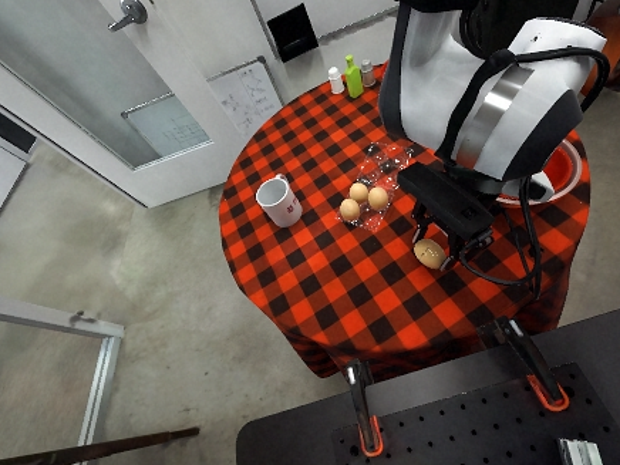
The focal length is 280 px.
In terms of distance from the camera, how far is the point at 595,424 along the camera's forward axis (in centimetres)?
27.2

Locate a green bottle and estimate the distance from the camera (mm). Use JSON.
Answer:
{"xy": [351, 78], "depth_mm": 838}

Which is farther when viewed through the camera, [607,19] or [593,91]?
[607,19]

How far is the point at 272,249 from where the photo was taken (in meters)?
0.703

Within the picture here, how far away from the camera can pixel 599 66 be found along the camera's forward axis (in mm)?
240

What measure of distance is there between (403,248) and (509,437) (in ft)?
1.164

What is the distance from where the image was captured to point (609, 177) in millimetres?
1189

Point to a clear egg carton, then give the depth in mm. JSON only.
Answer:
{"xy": [378, 168], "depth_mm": 683}

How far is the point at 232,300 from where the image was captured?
1.547 meters

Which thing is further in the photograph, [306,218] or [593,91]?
[306,218]

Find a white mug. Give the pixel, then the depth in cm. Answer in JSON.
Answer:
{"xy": [278, 192], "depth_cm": 72.5}

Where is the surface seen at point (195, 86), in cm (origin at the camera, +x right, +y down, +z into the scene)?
(-57.3, -74.6, 147.9)

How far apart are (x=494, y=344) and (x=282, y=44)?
1.658m

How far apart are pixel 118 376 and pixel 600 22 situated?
3080mm

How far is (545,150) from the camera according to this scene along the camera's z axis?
220mm

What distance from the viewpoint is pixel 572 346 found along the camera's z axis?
1.043 ft

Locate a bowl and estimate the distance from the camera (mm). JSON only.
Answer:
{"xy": [563, 144], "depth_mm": 502}

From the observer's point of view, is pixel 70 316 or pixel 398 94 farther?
pixel 70 316

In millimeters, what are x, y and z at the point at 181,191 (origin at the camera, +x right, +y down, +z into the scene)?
(-900, -292, 2069)

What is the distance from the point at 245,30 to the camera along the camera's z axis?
1.456 meters

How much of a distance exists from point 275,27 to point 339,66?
414 millimetres
